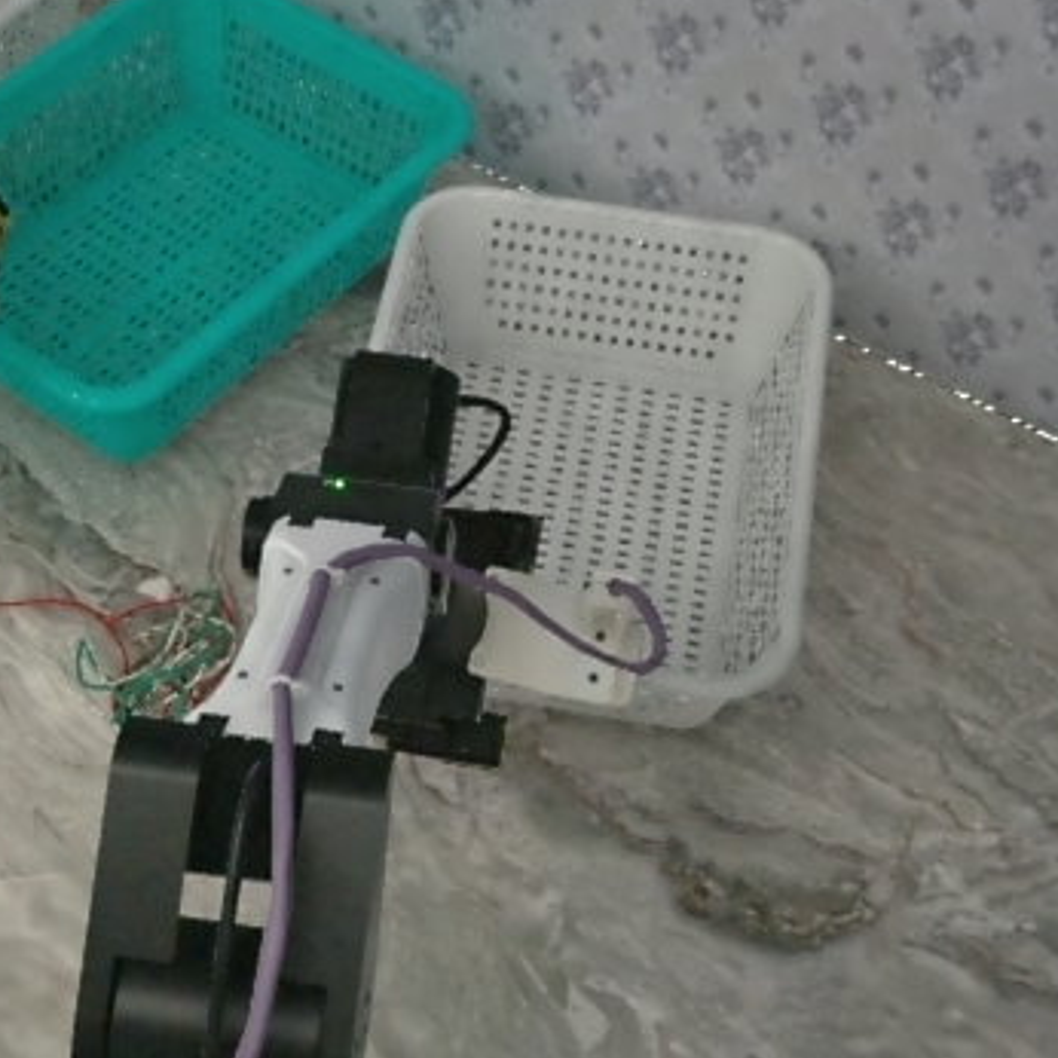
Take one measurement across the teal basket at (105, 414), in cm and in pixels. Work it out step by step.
Real size ≈ 25.4 cm
Edges: (57, 43), (299, 327)
Size in the image = √((299 − 57)² + (327 − 43)²) = 373 px
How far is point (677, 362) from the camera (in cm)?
142.8
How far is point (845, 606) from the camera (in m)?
1.326
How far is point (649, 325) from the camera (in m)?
1.470
